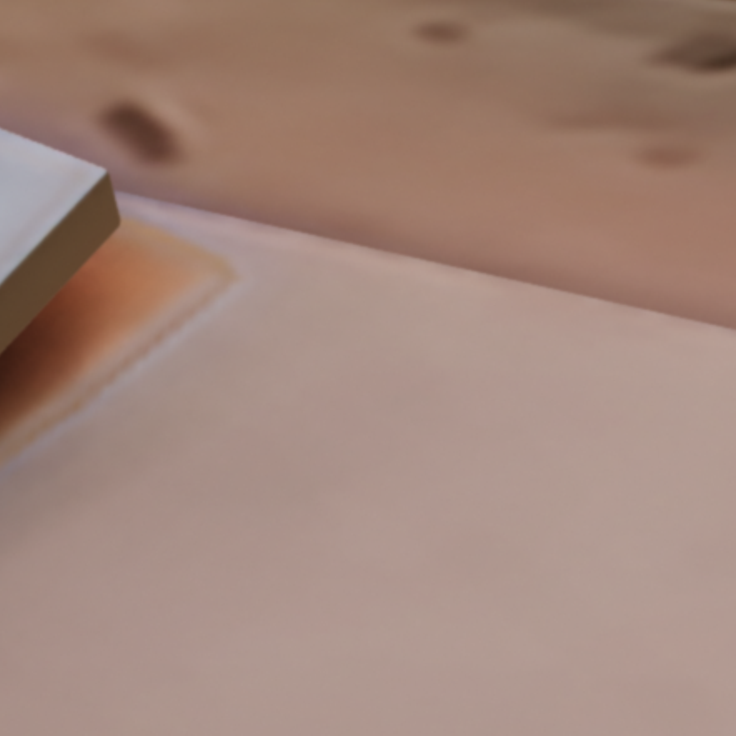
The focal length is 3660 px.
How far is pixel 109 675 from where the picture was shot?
32.0 cm

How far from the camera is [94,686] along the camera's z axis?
31.9 centimetres

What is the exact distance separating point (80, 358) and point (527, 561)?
2.01 inches

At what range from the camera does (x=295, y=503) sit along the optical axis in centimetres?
33.6

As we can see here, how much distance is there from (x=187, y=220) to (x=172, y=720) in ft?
0.23

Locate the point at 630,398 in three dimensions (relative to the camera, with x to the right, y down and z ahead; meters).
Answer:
(0.025, 0.003, 0.346)

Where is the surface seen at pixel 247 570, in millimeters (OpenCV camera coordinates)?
(-11, 18, 329)

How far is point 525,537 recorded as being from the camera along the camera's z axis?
1.089 ft

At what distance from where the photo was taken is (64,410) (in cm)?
34.6

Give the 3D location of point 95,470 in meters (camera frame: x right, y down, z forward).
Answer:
(-0.025, 0.010, 0.340)

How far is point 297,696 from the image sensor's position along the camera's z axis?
12.50 inches

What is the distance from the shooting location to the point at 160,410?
1.136ft

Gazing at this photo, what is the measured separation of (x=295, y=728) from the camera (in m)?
0.32

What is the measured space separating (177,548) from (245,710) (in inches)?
0.84

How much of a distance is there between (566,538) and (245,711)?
0.117ft

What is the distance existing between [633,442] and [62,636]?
0.06 m

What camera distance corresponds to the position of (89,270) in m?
0.36
